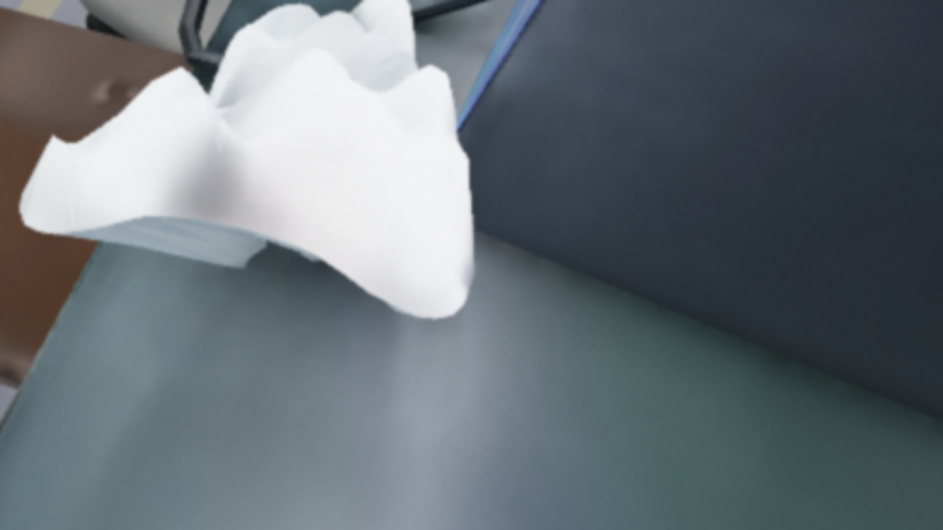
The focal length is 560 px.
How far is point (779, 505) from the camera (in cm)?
10.2
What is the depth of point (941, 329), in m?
0.084
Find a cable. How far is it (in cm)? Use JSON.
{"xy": [195, 48], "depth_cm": 12.4}
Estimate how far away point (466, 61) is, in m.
0.135
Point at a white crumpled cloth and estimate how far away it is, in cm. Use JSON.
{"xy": [336, 104], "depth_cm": 6.3}
